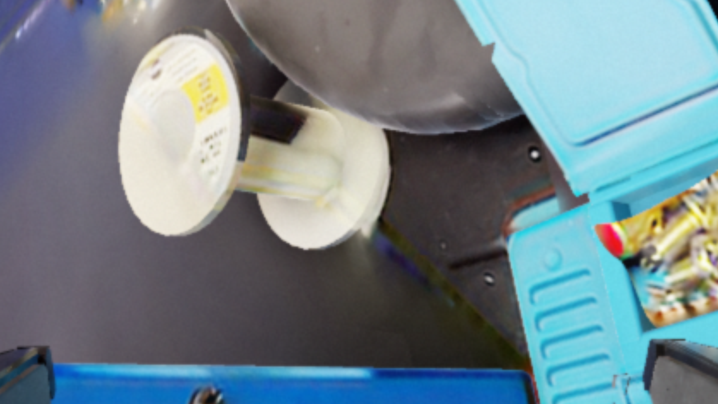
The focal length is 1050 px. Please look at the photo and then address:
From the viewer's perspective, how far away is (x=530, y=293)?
0.821 feet

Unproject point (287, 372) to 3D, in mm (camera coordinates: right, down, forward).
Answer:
(-14, 32, 195)

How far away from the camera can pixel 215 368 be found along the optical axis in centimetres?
18.4

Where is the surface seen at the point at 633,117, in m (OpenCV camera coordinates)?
(0.055, -0.017, 0.223)

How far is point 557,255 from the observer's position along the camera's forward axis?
0.808 feet

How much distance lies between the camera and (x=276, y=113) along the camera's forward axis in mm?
285

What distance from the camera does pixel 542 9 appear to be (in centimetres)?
22.1

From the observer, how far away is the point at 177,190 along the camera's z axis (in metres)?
0.27

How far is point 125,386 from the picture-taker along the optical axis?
16.8cm

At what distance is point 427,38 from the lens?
24.1 centimetres

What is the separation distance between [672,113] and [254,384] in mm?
100
